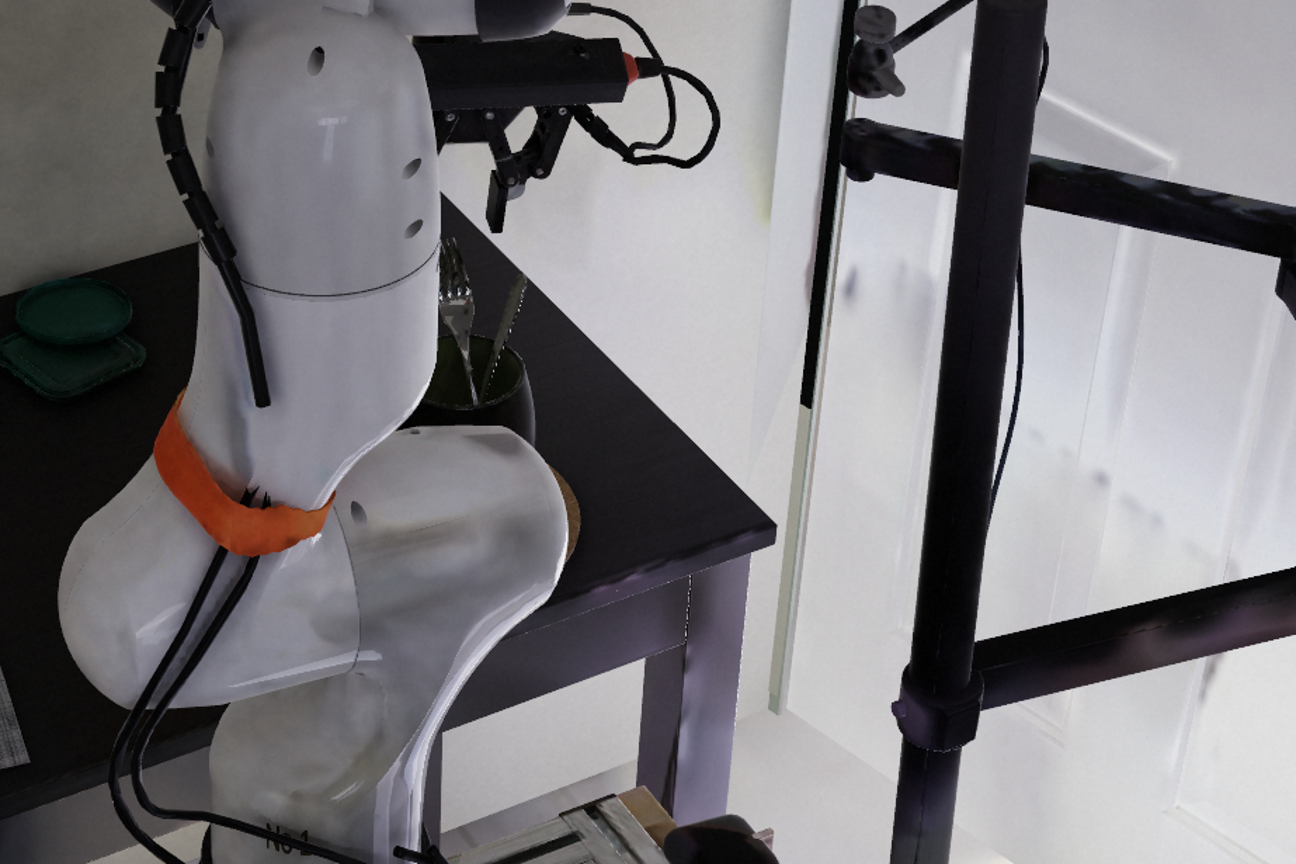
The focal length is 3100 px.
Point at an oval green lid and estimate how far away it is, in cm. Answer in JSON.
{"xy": [70, 312], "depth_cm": 230.1}
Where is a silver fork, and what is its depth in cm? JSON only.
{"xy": [461, 323], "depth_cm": 210.5}
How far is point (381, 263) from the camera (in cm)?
137.2
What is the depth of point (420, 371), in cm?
142.8
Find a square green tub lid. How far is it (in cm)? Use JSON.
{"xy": [25, 354], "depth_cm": 226.1}
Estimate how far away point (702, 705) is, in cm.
223.0
